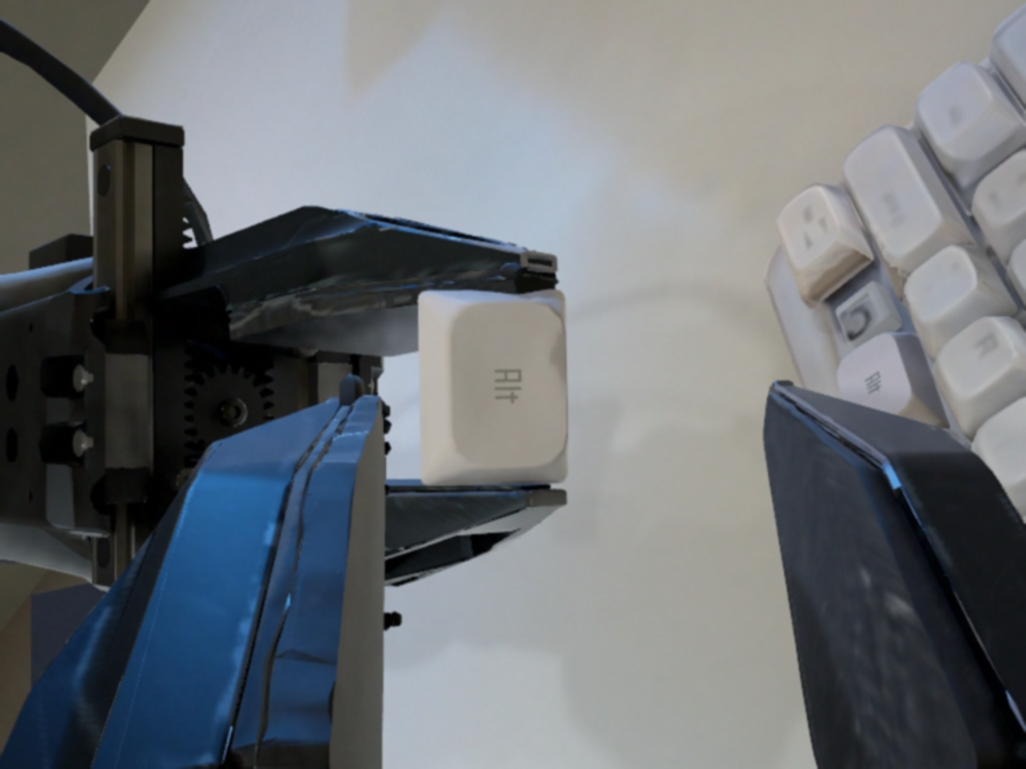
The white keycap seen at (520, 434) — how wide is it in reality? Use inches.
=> Just about 0.7 in.
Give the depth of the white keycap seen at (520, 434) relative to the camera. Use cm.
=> Looks like 12.9 cm.
